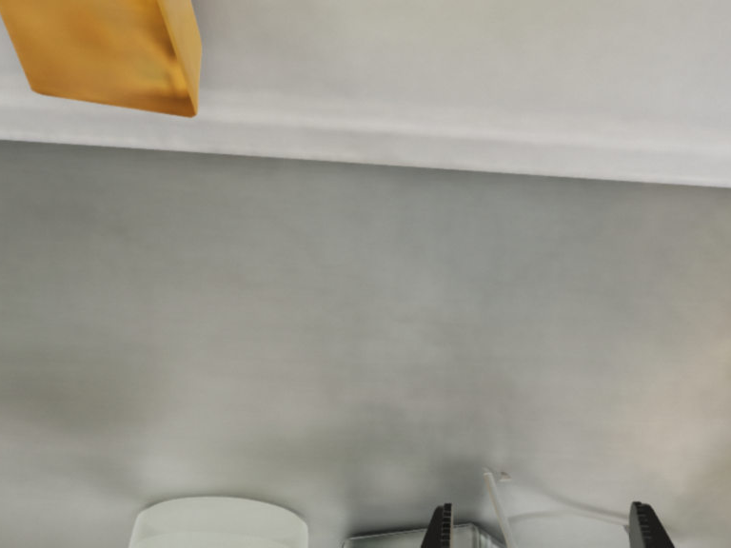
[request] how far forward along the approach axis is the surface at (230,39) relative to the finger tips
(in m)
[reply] 0.033
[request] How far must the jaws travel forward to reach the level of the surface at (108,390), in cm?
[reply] 9.2
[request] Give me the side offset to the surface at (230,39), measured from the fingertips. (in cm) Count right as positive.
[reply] -4.1
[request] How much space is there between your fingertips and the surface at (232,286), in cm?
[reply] 9.7
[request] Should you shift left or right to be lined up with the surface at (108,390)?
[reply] left
